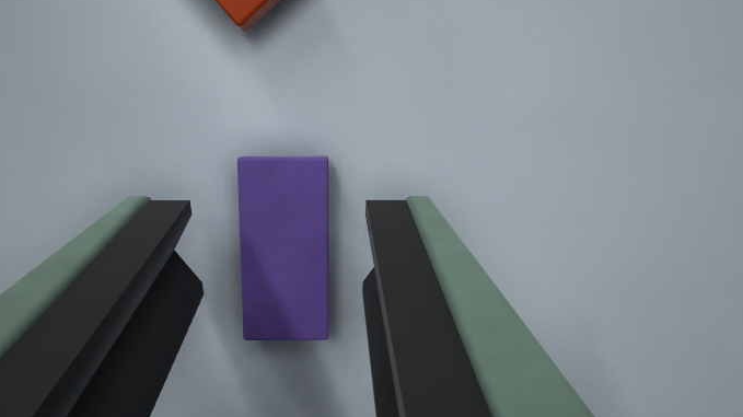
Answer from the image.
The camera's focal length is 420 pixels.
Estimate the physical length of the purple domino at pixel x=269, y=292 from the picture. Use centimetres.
Approximately 4.4 centimetres.
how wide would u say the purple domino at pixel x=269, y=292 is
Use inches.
Approximately 0.8 inches.
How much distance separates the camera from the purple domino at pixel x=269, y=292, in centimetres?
Approximately 9.9 centimetres.
